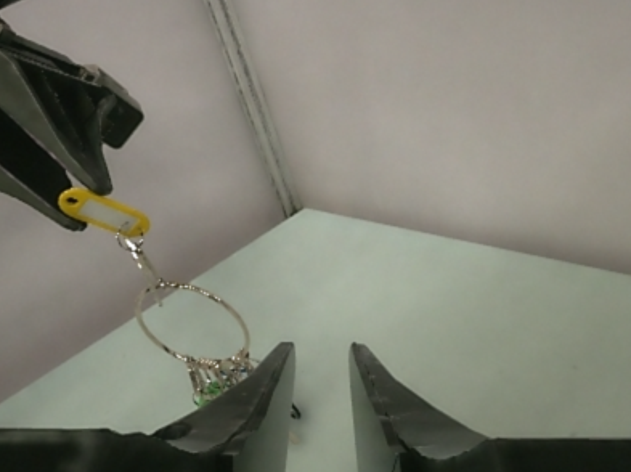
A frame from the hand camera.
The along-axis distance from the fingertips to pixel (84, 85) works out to 8 inches.
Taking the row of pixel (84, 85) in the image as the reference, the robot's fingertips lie below it.
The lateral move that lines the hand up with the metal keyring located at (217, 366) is 3 inches to the left.
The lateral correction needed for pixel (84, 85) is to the left.
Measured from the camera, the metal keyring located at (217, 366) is 12 inches away.
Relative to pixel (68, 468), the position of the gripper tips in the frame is higher.
